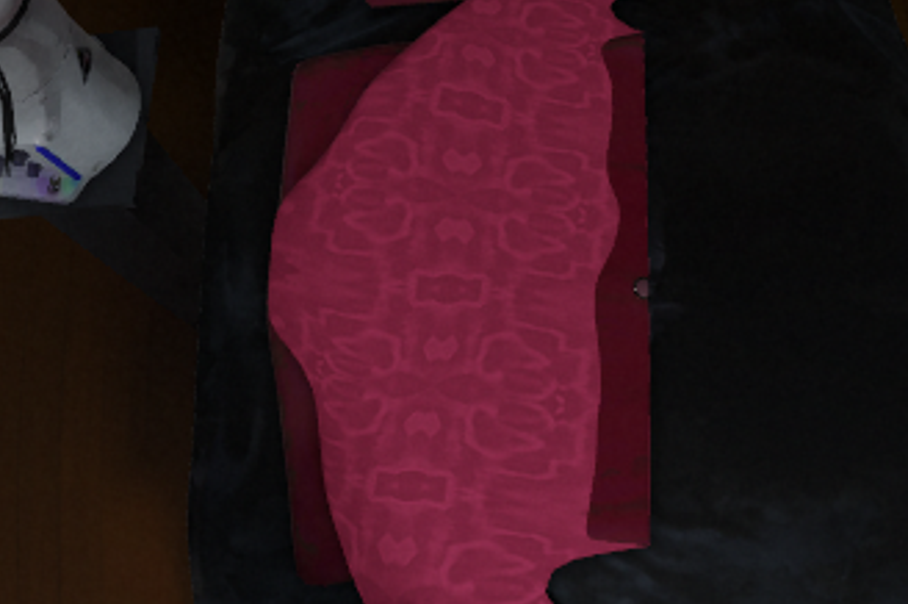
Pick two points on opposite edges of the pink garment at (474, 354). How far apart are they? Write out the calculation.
True size ≈ 33.3 cm
Edge pixels: (271, 358), (647, 352)
Apparent size = sqrt((647 - 271)^2 + (358 - 352)^2) = 376 px
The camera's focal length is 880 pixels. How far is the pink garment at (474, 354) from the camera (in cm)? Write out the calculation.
Distance = focal length * true size / apparent size = 880 * 33.3 / 376 = 77.9 cm
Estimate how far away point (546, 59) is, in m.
0.825
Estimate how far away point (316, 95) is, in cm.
80.3
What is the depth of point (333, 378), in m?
0.746
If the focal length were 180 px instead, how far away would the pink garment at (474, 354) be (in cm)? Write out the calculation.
Distance = focal length * true size / apparent size = 180 * 33.3 / 376 = 15.9 cm
